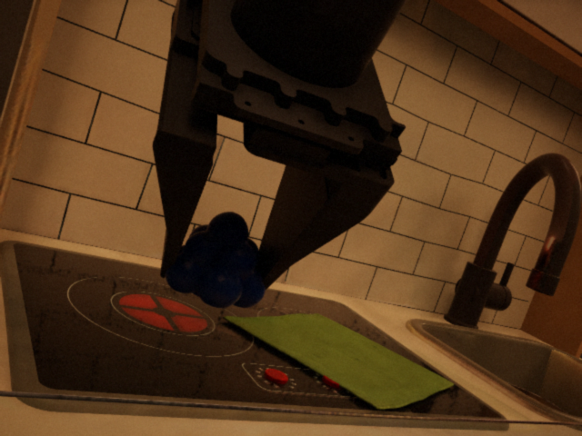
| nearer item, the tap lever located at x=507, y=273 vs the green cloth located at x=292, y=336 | The green cloth |
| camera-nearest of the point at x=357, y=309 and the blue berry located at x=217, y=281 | The blue berry located at x=217, y=281 |
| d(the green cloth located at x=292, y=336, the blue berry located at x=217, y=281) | 12.8 cm |
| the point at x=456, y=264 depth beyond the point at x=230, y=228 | 37.3 cm |
